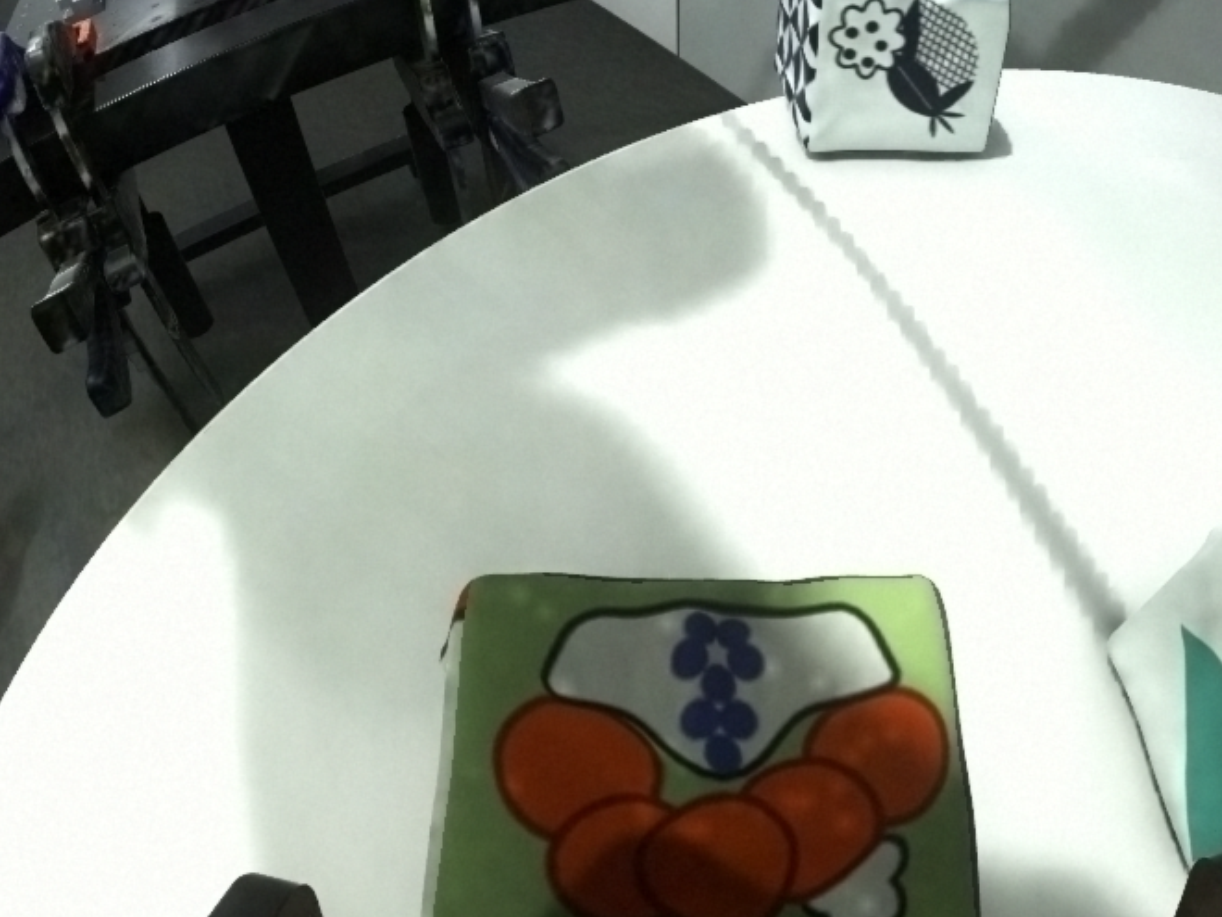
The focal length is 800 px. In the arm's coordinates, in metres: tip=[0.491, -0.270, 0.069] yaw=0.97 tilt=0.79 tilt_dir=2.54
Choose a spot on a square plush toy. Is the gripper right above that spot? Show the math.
Square plush toy: at (719, 879)
Where the gripper would land: (746, 899)
Gap right in the image ~ -0.003 m
Gap up in the image ~ 0.003 m
Image right, in the arm's axes = (cos(yaw), sin(yaw)) = (cos(0.97), sin(0.97)) = (0.565, 0.825)
Image up, in the arm's axes = (-sin(yaw), cos(yaw)) = (-0.825, 0.565)
Move = gap right * image right + gap up * image up = -0.003 * (0.565, 0.825) + 0.003 * (-0.825, 0.565) = (-0.004, -0.001) m
Target = tip + move = (0.491, -0.270) + (-0.004, -0.001) = (0.487, -0.271) m
Length of the move = sqrt((-0.004)**2 + (-0.001)**2) = 0.004 m
Lined up (within 0.02 m)? 0.004 < 0.02, so yes
